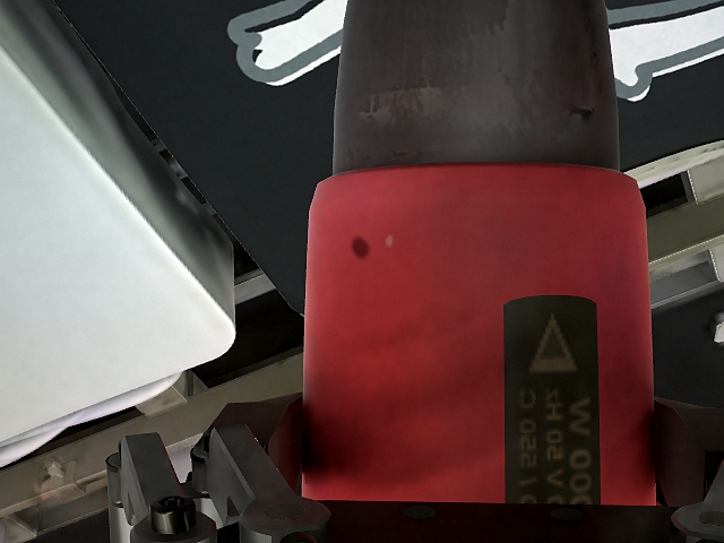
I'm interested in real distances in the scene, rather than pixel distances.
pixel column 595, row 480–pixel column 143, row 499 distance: 9.0 cm.
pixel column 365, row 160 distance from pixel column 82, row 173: 45.5 cm.
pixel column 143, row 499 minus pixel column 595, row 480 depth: -5.6 cm.
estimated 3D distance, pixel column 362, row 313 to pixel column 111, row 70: 42.4 cm.
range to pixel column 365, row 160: 19.9 cm.
